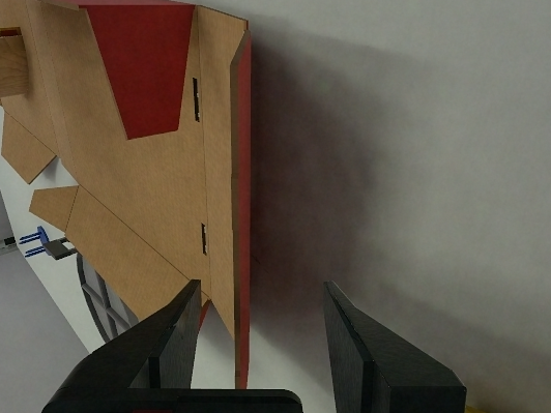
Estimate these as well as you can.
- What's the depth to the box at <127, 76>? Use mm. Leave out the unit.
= 211
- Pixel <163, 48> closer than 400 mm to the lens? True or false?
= True
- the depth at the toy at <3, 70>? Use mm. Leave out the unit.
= 495
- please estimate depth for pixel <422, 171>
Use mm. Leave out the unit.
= 173
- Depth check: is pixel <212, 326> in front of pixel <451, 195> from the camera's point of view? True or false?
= False
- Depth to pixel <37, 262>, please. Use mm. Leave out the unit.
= 896
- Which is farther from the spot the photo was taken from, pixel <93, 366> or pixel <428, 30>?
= pixel <428, 30>
